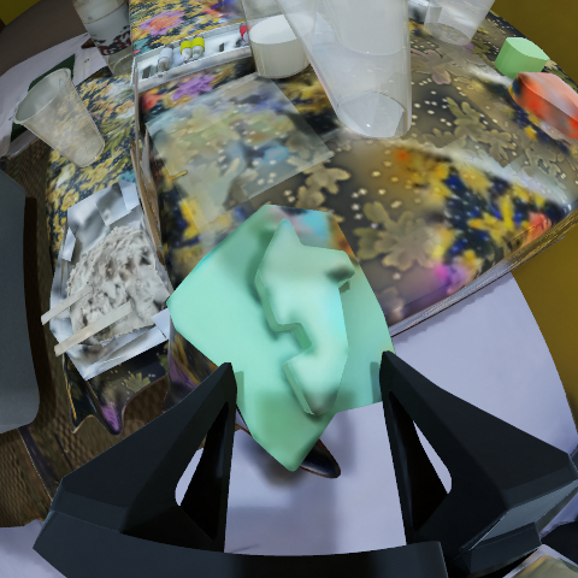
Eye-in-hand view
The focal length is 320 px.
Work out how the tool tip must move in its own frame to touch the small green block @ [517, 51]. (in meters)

Go 0.173 m right, 0.169 m up and 0.148 m forward.

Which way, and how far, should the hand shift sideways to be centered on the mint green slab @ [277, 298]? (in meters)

Estimate: 0.011 m left.

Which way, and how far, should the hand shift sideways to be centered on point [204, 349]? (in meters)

Estimate: 0.046 m left.

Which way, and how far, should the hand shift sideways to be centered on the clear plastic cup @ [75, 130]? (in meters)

Estimate: 0.252 m left.

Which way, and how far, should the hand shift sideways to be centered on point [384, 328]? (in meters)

Estimate: 0.036 m right.

